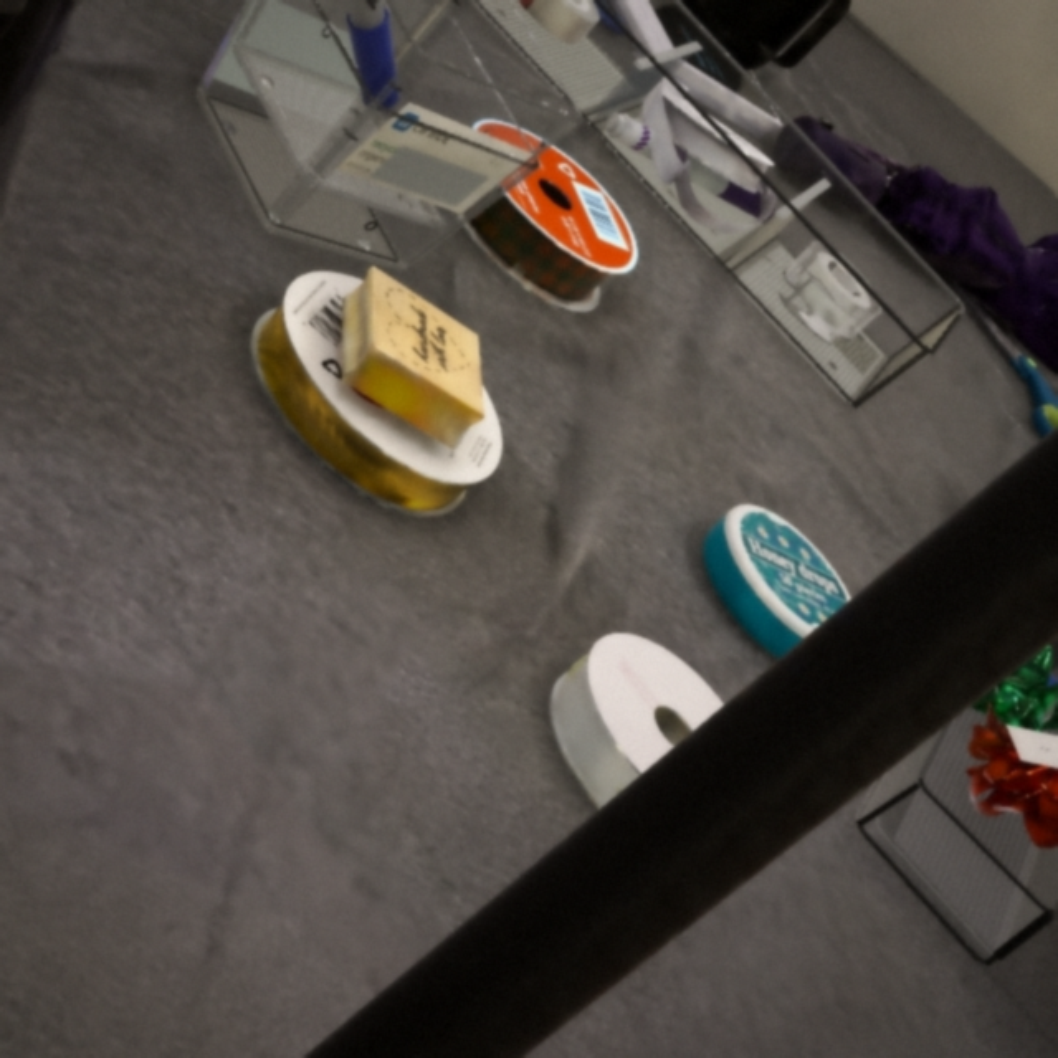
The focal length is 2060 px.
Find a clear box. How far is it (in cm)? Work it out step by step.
Pixel: (409, 202)
Opposite edges: (213, 58), (452, 233)
Size in pixels = √((452 − 213)² + (233 − 58)²) = 296 px
Actual size ≈ 11.6 cm
Distance from the camera = focal length × actual size ÷ size in pixels = 2060 × 11.6 ÷ 296 = 80.7 cm
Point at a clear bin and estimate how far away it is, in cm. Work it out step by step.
Pixel: (485, 63)
Opposite edges: (324, 7), (576, 103)
Size in pixels = √((576 − 324)² + (103 − 7)²) = 270 px
Actual size ≈ 10.9 cm
Distance from the camera = focal length × actual size ÷ size in pixels = 2060 × 10.9 ÷ 270 = 83.2 cm
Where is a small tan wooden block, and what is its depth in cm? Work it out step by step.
Pixel: (443, 374)
Opposite edges: (342, 315), (484, 408)
Size in pixels = √((484 − 342)² + (408 − 315)²) = 170 px
Actual size ≈ 6.1 cm
Distance from the camera = focal length × actual size ÷ size in pixels = 2060 × 6.1 ÷ 170 = 73.9 cm
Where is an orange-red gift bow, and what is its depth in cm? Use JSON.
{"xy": [1009, 771], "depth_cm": 86.7}
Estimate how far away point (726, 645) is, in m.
0.838
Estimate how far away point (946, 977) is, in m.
0.783
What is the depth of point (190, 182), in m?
0.782
